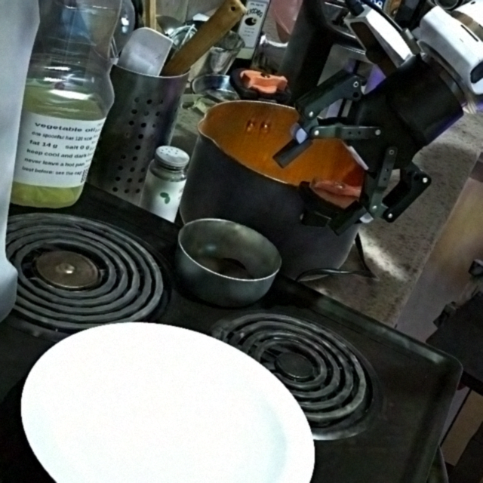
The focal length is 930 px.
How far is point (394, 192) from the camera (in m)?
0.910
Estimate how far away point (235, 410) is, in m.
0.795
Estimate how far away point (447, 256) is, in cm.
180.4
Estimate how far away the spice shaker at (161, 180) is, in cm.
104.3
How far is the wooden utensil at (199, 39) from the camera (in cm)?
101.5
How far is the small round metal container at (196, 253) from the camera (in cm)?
93.9
